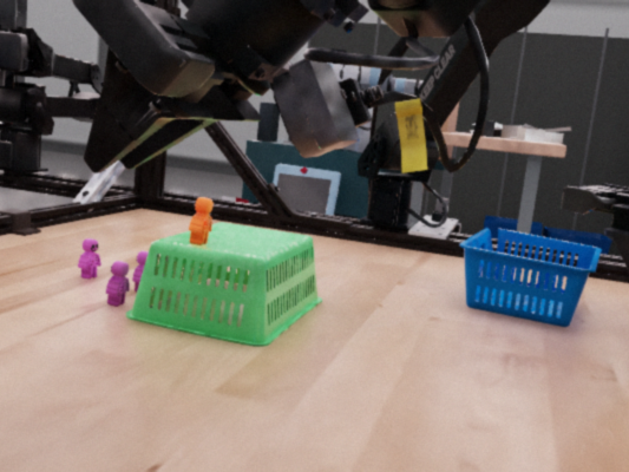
### From where this photo was taken, how far away is the blue basket located at 559,305 (centimeters)?
Its depth is about 70.3 centimetres.

### Does the green basket located at 283,289 lie farther from the camera than the point at 387,1? Write 1 for yes and 0 for no.
1

### Please tell me the depth of the point at 4,115 as seen from the camera. Answer in centimeters.
Approximately 107.0 centimetres.

